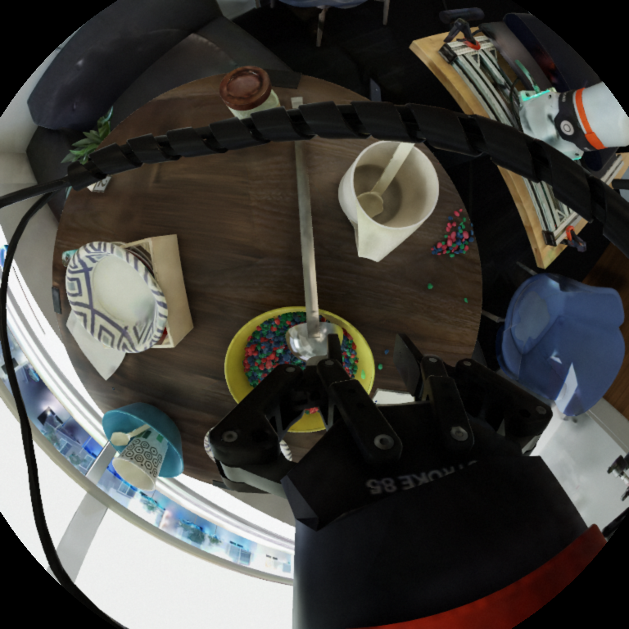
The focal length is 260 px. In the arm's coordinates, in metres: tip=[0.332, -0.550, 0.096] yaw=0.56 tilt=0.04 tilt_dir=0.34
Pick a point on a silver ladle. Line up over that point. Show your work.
Silver ladle: at (311, 335)
Spot straight below the gripper: (339, 286)
Gap right in the image ≈ -0.036 m
Gap up in the image ≈ -0.028 m
Image right, in the arm's axes = (cos(yaw), sin(yaw)) = (cos(0.56), sin(0.56)) = (0.847, 0.531)
Image up, in the arm's axes = (-sin(yaw), cos(yaw)) = (-0.531, 0.847)
Move = gap right · image right + gap up · image up = -0.036 · (0.847, 0.531) + (-0.028) · (-0.531, 0.847) = (-0.016, -0.043) m
New position = tip + move = (0.332, -0.550) + (-0.016, -0.043) = (0.316, -0.593) m
Length of the move = √((-0.016)² + (-0.043)²) = 0.046 m
Lined up before moving (within 0.02 m)? 0.046 ≥ 0.02, so no
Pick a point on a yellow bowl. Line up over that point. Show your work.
Yellow bowl: at (236, 382)
Spot straight below the gripper: (339, 286)
Gap right in the image ≈ -0.129 m
Gap up in the image ≈ -0.106 m
Image right, in the arm's axes = (cos(yaw), sin(yaw)) = (cos(0.56), sin(0.56)) = (0.847, 0.531)
Image up, in the arm's axes = (-sin(yaw), cos(yaw)) = (-0.531, 0.847)
Move = gap right · image right + gap up · image up = -0.129 · (0.847, 0.531) + (-0.106) · (-0.531, 0.847) = (-0.053, -0.158) m
New position = tip + move = (0.332, -0.550) + (-0.053, -0.158) = (0.279, -0.708) m
Length of the move = √((-0.053)² + (-0.158)²) = 0.167 m
Lined up before moving (within 0.02 m)? 0.167 ≥ 0.02, so no
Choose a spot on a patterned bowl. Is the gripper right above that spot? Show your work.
Patterned bowl: at (124, 324)
Spot straight below the gripper: (339, 286)
Gap right in the image ≈ -0.290 m
Gap up in the image ≈ -0.033 m
Image right, in the arm's axes = (cos(yaw), sin(yaw)) = (cos(0.56), sin(0.56)) = (0.847, 0.531)
Image up, in the arm's axes = (-sin(yaw), cos(yaw)) = (-0.531, 0.847)
Move = gap right · image right + gap up · image up = -0.290 · (0.847, 0.531) + (-0.033) · (-0.531, 0.847) = (-0.228, -0.182) m
New position = tip + move = (0.332, -0.550) + (-0.228, -0.182) = (0.104, -0.732) m
Length of the move = √((-0.228)² + (-0.182)²) = 0.292 m
Lined up (within 0.02 m)? 0.292 ≥ 0.02, so no
